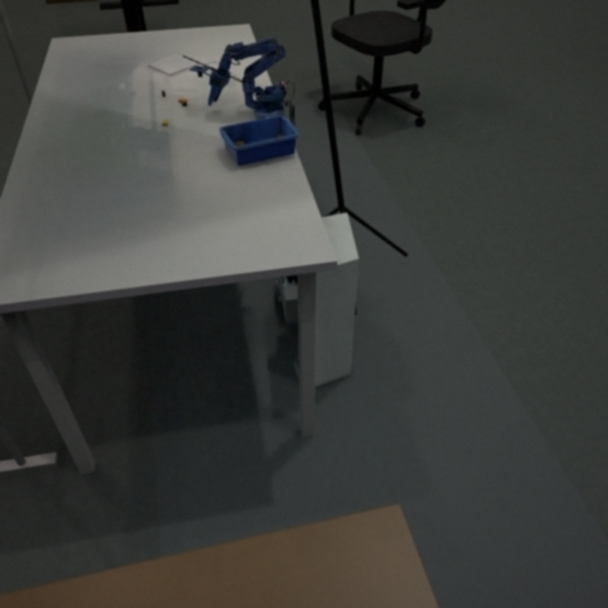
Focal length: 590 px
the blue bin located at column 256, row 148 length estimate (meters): 0.21
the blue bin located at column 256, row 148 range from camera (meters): 1.62
